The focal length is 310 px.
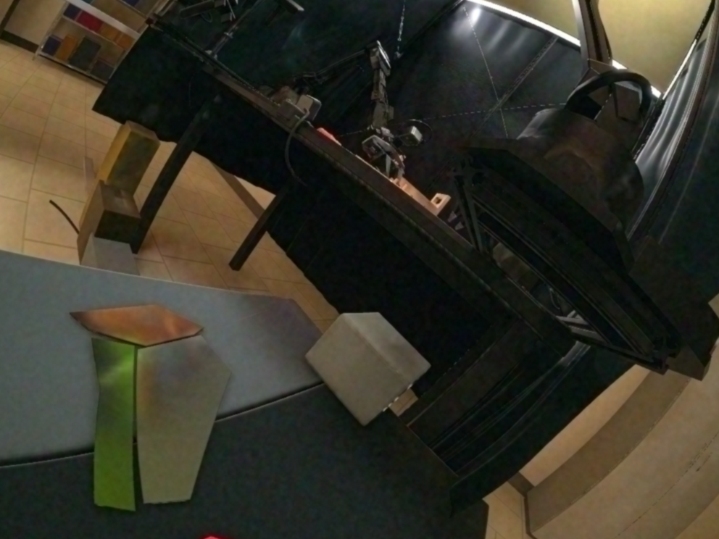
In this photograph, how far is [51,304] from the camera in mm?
165

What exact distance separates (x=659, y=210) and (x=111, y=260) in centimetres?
119.2

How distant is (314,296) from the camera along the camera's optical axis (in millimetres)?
2061

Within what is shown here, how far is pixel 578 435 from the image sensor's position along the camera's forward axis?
55.35 inches

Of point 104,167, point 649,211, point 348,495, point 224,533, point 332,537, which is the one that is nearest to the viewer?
point 224,533

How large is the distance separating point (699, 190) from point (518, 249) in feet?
1.155

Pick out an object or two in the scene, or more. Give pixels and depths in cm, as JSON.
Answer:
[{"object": "green card", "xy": [117, 358], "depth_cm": 18.5}, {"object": "small carton", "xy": [388, 367], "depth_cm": 34.7}, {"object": "grey card", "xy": [167, 423], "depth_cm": 17.9}, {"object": "orange card", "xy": [162, 323], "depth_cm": 25.6}]

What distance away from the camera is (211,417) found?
0.703 feet

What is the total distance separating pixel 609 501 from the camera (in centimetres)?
90.2

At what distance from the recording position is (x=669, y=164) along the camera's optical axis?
279 mm

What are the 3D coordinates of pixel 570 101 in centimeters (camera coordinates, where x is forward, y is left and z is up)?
(14.1, -12.9, 10.3)

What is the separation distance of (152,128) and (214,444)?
3.612 ft

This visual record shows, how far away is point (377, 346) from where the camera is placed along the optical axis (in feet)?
1.197

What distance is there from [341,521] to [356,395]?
0.543 feet

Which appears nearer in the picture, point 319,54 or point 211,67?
point 211,67

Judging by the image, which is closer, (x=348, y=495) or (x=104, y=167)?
(x=348, y=495)

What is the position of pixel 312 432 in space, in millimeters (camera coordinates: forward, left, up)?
(289, 48, -167)

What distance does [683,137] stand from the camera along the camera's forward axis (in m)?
0.265
